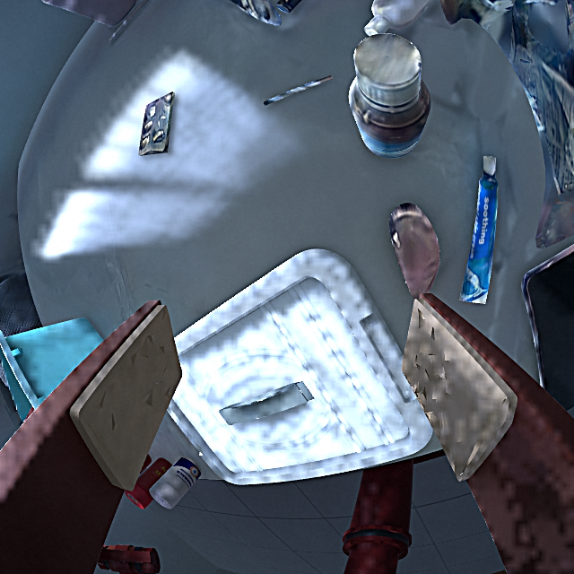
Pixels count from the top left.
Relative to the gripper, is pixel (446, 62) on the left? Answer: No
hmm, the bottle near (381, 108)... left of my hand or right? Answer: Right
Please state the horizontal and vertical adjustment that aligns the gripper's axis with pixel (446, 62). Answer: 0.130 m to the right and 0.156 m up
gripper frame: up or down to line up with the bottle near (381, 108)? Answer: Up
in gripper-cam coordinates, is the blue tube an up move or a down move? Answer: Up
